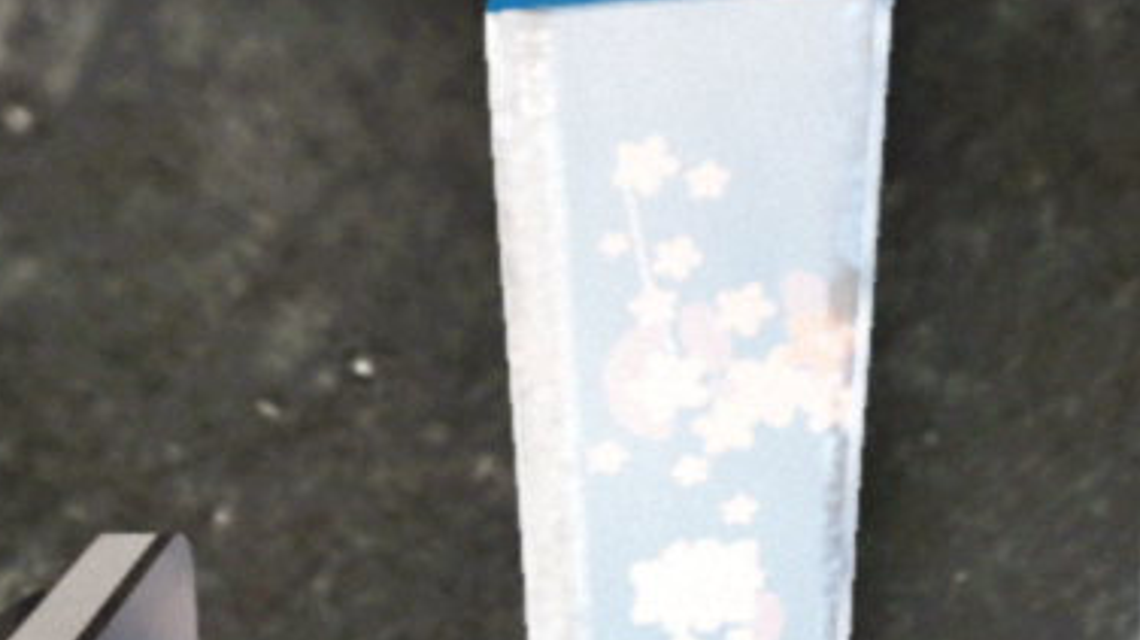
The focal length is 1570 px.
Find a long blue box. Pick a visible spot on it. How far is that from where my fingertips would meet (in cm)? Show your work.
Where the fingertips would meet: pixel (669, 594), depth ≈ 14.8 cm
Long blue box: pixel (683, 310), depth ≈ 21.1 cm
Ahead = object depth − fingertip depth = 21.1 − 14.8 = 6.3 cm
Right of the fingertips ≈ 0.2 cm
Down from the fingertips ≈ -1.9 cm
Straight-line distance = √(ahead² + right² + down²) = √(6.3² + 0.2² + (-1.9)²) = 6.6 cm
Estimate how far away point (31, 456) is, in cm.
26.4
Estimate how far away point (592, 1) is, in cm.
19.0
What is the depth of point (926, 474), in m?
0.268
